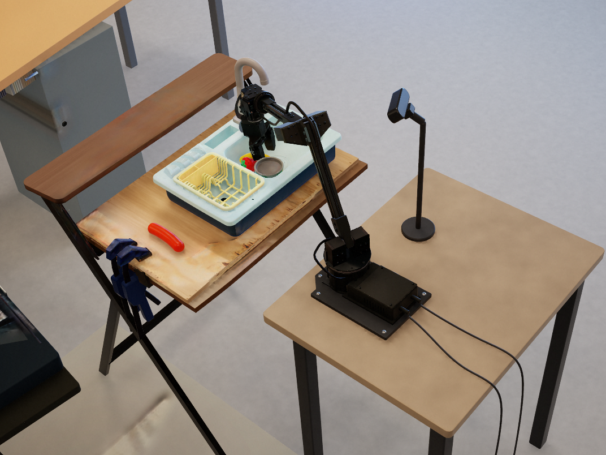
Point x=274, y=200 is how far from the camera in centimetres? Roughly is fine. Spell it out. Answer: two hundred five centimetres
From the camera, how far is the yellow dish rack at x=201, y=167 in centimetres? Roughly is fine. Spell it out. Answer: two hundred six centimetres
Tell me the distance from the viewpoint to the gray faucet at x=260, y=72. Answer in centimetres. Roughly is fine. Spell it out. Answer: two hundred five centimetres
Would you say the red sausage shaped toy at x=164, y=231 lies more than 100 centimetres from where the camera is? Answer: yes
So how far is the red sausage shaped toy at x=164, y=231 from point x=274, y=200 in centimetres? Roughly is fine. Spell it out. Answer: twenty-six centimetres
